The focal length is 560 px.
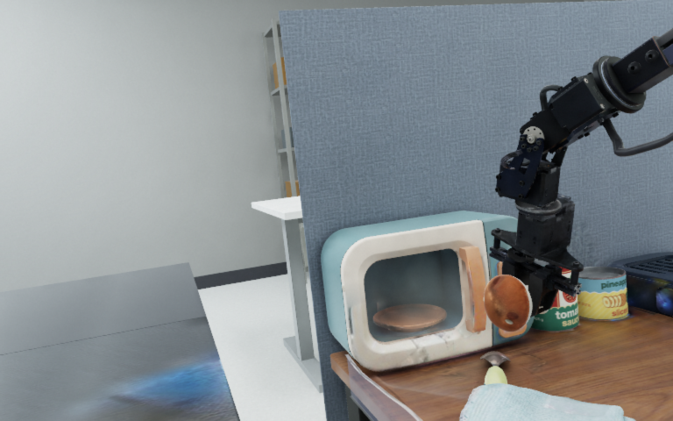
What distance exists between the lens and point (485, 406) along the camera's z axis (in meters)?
0.46

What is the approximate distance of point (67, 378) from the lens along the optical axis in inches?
22.21

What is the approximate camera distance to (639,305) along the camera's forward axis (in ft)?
2.40

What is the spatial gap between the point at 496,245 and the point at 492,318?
0.270 feet

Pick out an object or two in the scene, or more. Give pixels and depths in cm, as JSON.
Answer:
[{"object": "utensil", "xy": [498, 358], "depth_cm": 58.6}, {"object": "mushroom", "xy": [505, 313], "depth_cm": 49.6}]

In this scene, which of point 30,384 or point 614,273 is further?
point 614,273

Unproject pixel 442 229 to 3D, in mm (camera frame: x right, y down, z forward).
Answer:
(118, 21, 616)

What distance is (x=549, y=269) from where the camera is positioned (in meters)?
0.51

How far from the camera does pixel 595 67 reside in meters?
0.41

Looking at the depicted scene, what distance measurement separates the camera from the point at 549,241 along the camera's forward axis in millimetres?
505

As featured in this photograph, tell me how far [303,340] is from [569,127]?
7.053ft

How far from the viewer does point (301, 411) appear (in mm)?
2041

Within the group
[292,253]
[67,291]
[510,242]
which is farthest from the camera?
[292,253]

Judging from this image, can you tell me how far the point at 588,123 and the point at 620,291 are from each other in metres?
0.38

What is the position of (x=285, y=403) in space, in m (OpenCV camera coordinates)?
(-0.196, 0.739, 2.122)

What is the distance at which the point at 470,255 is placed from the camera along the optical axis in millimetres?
615

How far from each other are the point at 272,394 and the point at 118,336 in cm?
163.4
